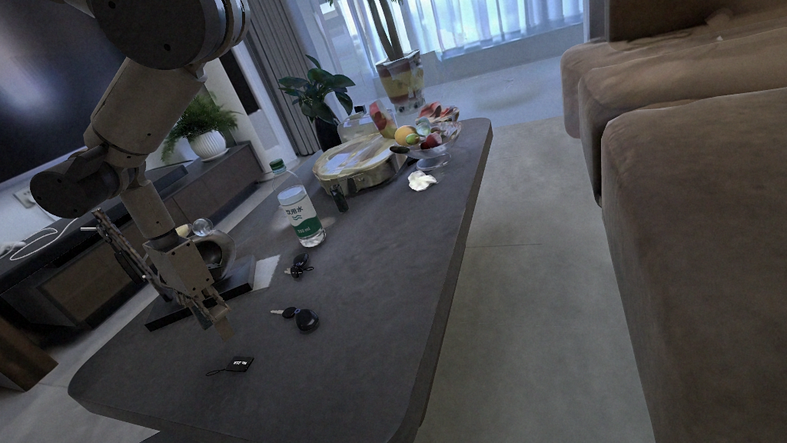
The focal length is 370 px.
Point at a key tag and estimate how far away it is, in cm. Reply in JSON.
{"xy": [234, 364], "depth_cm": 64.2}
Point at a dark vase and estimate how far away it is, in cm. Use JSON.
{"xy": [326, 121], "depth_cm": 137.1}
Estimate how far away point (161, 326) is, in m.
0.81
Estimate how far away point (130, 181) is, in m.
0.48
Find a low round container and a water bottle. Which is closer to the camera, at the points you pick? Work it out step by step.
Low round container: pixel (390, 170), depth ≈ 109.5 cm
Water bottle: pixel (287, 182), depth ≈ 82.5 cm
Compare the depths: 82.5 < 109.5
Closer to the camera: water bottle
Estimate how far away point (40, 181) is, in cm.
38.6
